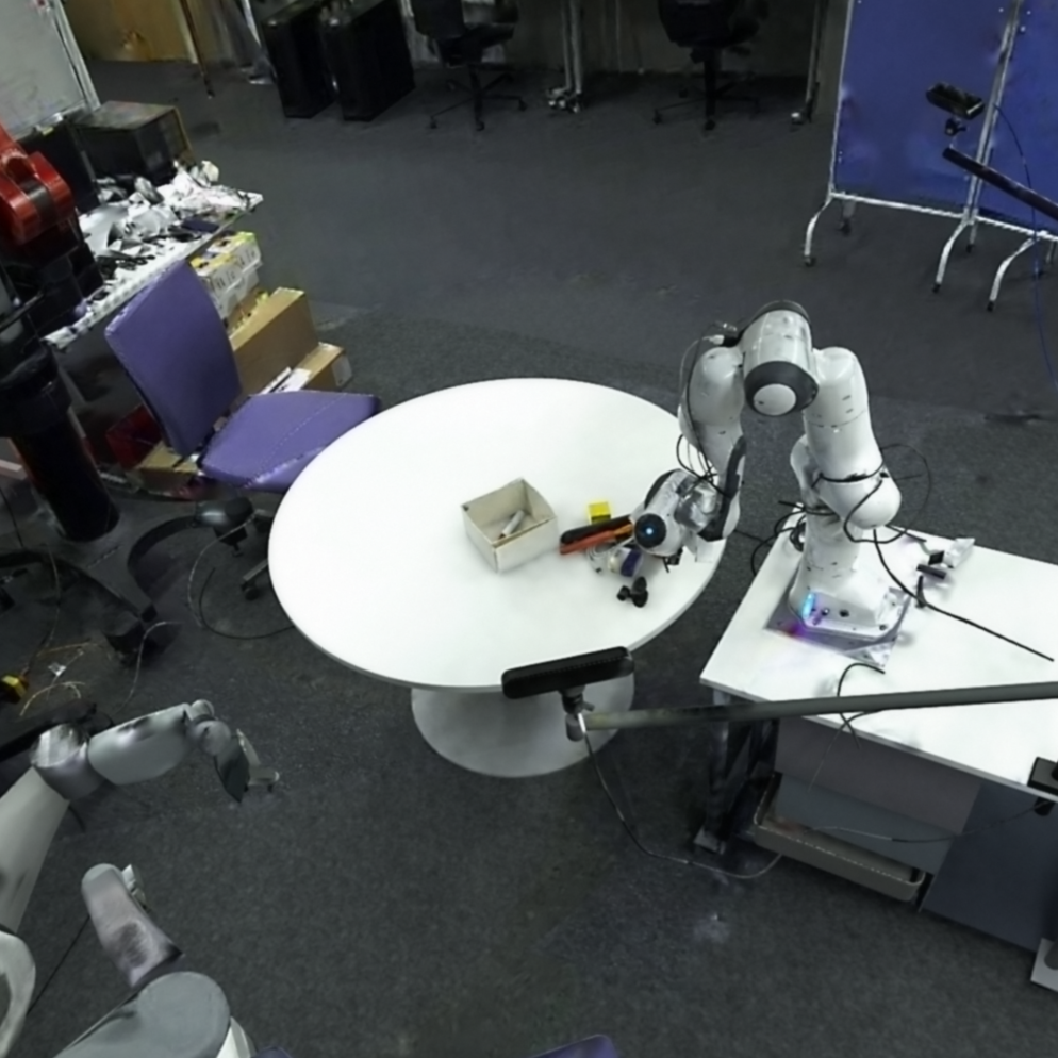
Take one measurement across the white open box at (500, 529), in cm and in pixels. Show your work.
Real size ≈ 21.8 cm
Opposite edges: (472, 542), (551, 506)
Size in the image = √((551 − 472)² + (542 − 506)²) = 87 px
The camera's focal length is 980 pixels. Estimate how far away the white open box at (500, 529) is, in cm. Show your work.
Depth = focal length × real size ÷ size in the image = 980 × 21.8 ÷ 87 = 245.6 cm
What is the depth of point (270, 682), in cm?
326.8
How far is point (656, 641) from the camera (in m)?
3.167
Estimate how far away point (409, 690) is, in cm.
317.2
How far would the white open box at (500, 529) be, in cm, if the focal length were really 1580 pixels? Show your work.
Depth = focal length × real size ÷ size in the image = 1580 × 21.8 ÷ 87 = 395.9 cm
